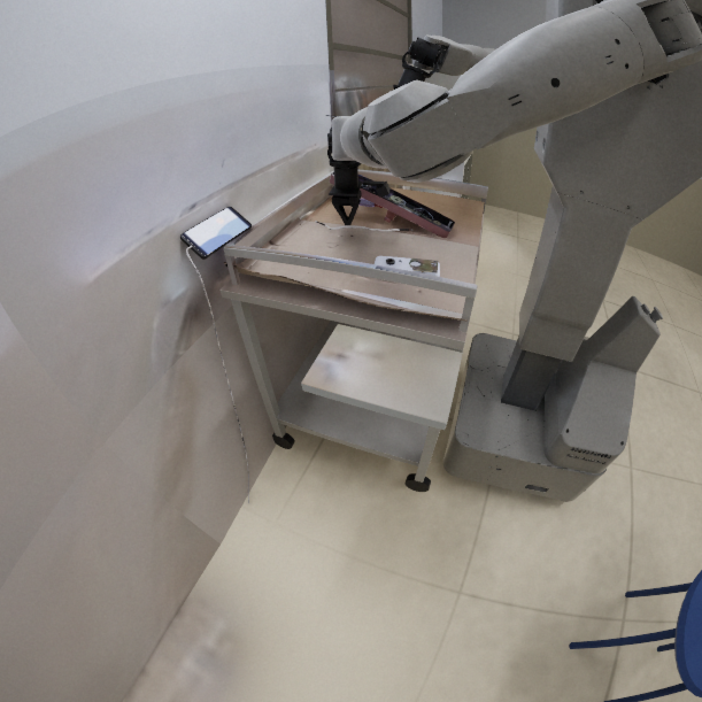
Q1. How do the long reddish-pink housing seen at 411,209 and the thin black screen seen at 218,231 compare, which is closer to the camera?
A1. The thin black screen

Q2. The point at 472,90 is how far from the camera?
A2. 25.8 centimetres

Q3. Between the long reddish-pink housing seen at 411,209 and the thin black screen seen at 218,231, how far is it?
A3. 51.1 centimetres

Q4. From this vantage point, how far off is the point at 99,472?
A4. 54.7 centimetres

Q5. the camera and the point at 480,355 less than 55 centimetres apart? (yes/no)
A5. No

Q6. Are the camera and the point at 180,70 separated by more than 20 centimetres? (yes/no)
A6. Yes

